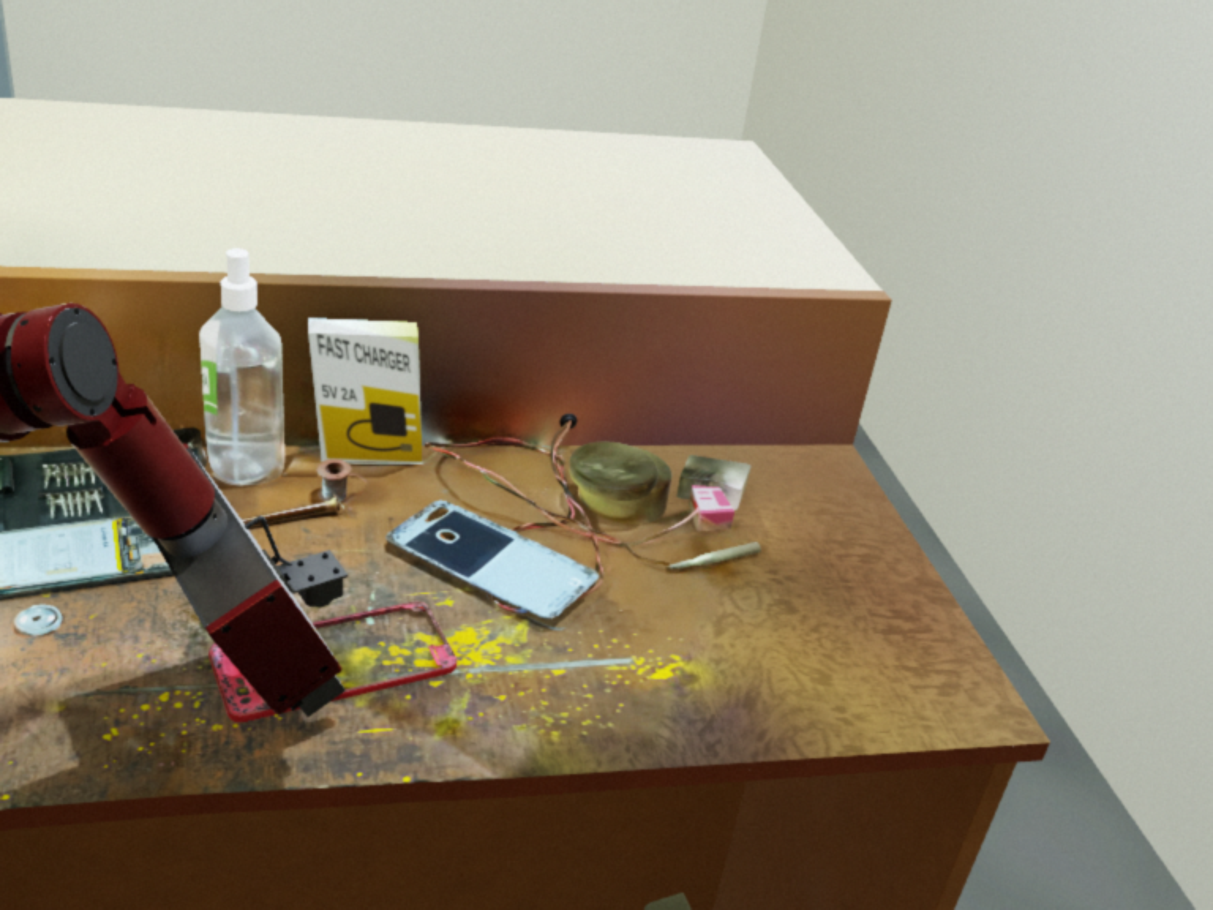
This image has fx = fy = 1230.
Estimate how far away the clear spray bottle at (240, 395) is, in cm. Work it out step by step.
Actual size ≈ 6.0 cm
Opposite edges: (204, 397), (282, 393)
Apparent size = √((282 − 204)² + (397 − 393)²) = 78 px
Distance = focal length × actual size ÷ apparent size = 1230 × 6.0 ÷ 78 = 94.6 cm
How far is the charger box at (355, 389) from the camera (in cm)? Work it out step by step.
Actual size ≈ 8.4 cm
Opposite edges: (314, 391), (420, 388)
Apparent size = √((420 − 314)² + (391 − 388)²) = 106 px
Distance = focal length × actual size ÷ apparent size = 1230 × 8.4 ÷ 106 = 97.5 cm
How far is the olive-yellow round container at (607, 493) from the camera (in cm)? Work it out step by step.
Actual size ≈ 8.5 cm
Opposite edges: (568, 469), (667, 494)
Apparent size = √((667 − 568)² + (494 − 469)²) = 102 px
Distance = focal length × actual size ÷ apparent size = 1230 × 8.5 ÷ 102 = 102.5 cm
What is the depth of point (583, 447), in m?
1.04
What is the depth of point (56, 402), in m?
0.57
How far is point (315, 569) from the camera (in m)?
0.75
